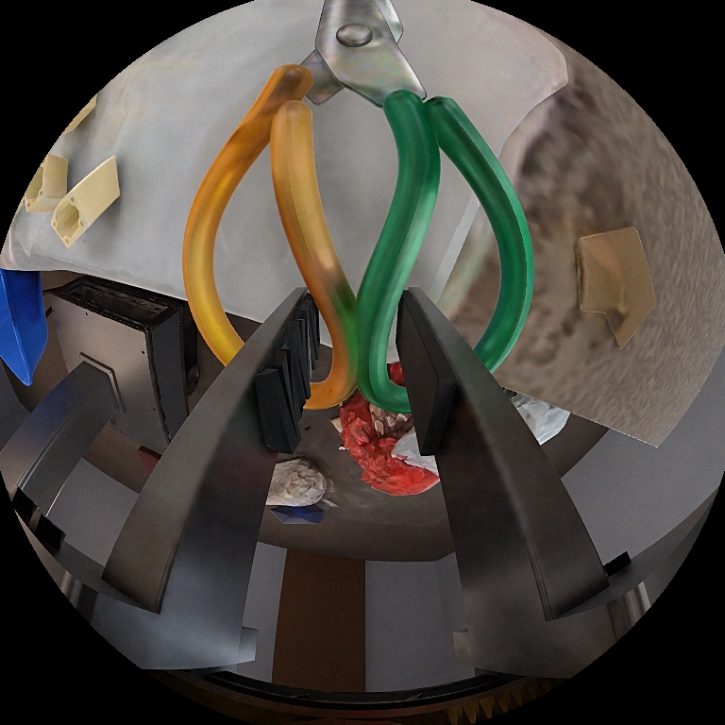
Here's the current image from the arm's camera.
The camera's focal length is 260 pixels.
closer: the red plastic bag at 356,418 or the scissors at 308,233:
the scissors
closer one (the spot at 547,345, the spot at 527,192):
the spot at 527,192
farther one between the spot at 512,385 and the spot at 232,242:
the spot at 512,385
